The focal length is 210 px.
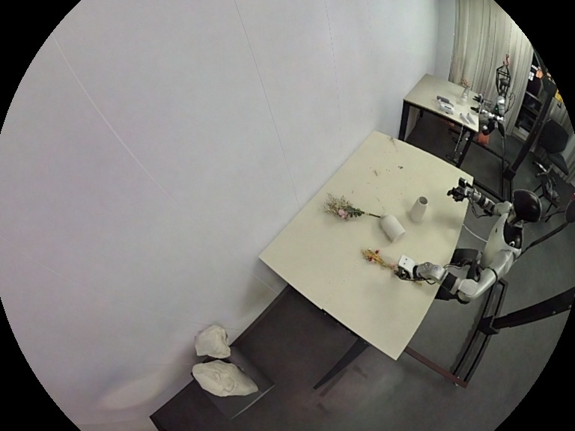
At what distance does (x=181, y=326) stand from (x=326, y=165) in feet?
3.68

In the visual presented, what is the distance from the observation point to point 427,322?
46.42 inches

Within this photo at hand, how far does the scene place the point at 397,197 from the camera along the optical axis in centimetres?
100.7

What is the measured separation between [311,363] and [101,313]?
1369 mm

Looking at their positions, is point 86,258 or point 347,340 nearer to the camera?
point 86,258

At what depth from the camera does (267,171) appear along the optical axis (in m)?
0.77

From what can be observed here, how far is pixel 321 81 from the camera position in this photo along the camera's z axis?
70.8 centimetres

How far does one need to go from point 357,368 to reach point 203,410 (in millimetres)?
1352

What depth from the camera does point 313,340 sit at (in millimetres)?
1340

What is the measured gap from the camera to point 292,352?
1.32m

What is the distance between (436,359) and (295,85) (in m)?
1.94

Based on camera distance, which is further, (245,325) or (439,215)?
(245,325)

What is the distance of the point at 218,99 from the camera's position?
47.1 cm

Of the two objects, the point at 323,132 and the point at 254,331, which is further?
the point at 254,331

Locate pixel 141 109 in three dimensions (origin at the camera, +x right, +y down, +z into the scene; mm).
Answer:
(-327, -236, 335)

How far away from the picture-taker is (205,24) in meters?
0.31

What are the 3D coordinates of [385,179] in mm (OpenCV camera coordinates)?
(572, -211, 1091)

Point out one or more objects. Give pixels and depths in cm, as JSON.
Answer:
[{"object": "tall tapered white vase", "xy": [414, 212], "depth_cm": 87.0}, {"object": "flower bouquet", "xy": [344, 212], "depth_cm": 95.5}]
